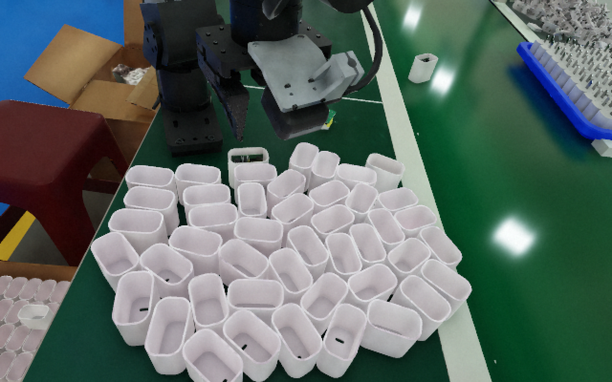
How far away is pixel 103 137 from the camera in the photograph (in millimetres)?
971

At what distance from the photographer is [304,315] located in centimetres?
30.8

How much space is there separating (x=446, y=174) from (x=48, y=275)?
31.34 inches

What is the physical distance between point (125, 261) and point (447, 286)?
32.1 cm

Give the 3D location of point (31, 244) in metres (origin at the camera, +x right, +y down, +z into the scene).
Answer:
(-0.884, 0.174, 1.192)

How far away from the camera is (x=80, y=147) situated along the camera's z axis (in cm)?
88.4

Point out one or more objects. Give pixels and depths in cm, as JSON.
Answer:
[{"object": "empty white housing", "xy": [200, 356], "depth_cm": 31.4}]

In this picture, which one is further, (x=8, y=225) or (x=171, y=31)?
(x=8, y=225)

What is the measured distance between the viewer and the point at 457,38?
0.898 m

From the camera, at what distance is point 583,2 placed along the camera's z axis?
97.3 centimetres

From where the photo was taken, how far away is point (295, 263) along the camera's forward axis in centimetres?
35.5

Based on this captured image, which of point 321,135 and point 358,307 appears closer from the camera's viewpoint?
point 358,307

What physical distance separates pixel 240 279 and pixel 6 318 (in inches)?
25.03

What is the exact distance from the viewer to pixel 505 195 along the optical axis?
1.708 feet

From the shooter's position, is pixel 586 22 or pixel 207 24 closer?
pixel 207 24

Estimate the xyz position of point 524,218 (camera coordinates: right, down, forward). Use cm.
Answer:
(29.1, 3.6, 49.4)

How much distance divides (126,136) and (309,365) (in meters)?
1.173

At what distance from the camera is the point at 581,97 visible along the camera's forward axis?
670 millimetres
